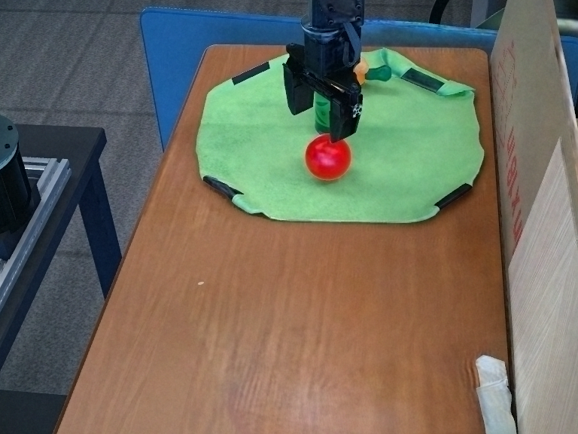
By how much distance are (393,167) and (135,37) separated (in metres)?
1.741

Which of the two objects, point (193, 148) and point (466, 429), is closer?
point (466, 429)

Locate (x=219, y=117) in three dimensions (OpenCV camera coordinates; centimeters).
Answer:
(-7.6, -10.9, 95.4)

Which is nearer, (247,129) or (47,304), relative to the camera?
(247,129)

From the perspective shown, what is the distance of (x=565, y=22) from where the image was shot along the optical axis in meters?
1.562

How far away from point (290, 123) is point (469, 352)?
13.67 inches

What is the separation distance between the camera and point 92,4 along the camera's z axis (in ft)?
8.609

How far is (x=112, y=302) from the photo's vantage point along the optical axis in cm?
75.9

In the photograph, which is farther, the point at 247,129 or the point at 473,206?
the point at 247,129

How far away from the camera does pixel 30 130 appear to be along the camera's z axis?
39.85 inches

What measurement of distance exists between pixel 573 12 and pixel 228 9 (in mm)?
1219

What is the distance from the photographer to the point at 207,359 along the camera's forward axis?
0.708 meters

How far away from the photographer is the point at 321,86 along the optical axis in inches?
31.30

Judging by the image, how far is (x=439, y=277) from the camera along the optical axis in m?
0.764

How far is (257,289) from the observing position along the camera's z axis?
763 millimetres

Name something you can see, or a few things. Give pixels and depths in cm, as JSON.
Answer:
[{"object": "white strip", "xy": [499, 393], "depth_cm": 66.6}, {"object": "red round toy fruit", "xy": [320, 159], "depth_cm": 83.5}]

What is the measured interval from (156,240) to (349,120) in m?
0.211

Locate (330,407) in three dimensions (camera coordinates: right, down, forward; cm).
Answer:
(3.2, 14.5, 66.8)
